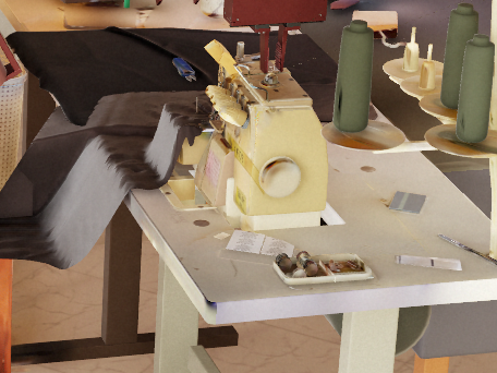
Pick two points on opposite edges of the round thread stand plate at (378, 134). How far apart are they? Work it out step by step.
Real size ≈ 12.8 cm
Edge pixels: (321, 135), (405, 135)
Size in the image = 405 − 321 = 84 px
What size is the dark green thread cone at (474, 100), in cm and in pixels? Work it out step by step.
Real size ≈ 16.9 cm
Edge pixels: (470, 142), (481, 33)
Size in the image = √((481 − 470)² + (142 − 33)²) = 110 px
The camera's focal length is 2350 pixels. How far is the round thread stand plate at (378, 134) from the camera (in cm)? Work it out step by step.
Depth = focal length × real size ÷ size in the image = 2350 × 12.8 ÷ 84 = 358.1 cm
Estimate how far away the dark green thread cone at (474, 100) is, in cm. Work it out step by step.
Depth = focal length × real size ÷ size in the image = 2350 × 16.9 ÷ 110 = 361.0 cm
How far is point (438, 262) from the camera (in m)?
3.66
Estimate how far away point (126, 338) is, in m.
5.03
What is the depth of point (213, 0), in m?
4.70
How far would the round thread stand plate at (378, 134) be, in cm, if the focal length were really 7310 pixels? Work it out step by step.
Depth = focal length × real size ÷ size in the image = 7310 × 12.8 ÷ 84 = 1113.9 cm
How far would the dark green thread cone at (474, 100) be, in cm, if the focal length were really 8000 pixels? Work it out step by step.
Depth = focal length × real size ÷ size in the image = 8000 × 16.9 ÷ 110 = 1229.1 cm
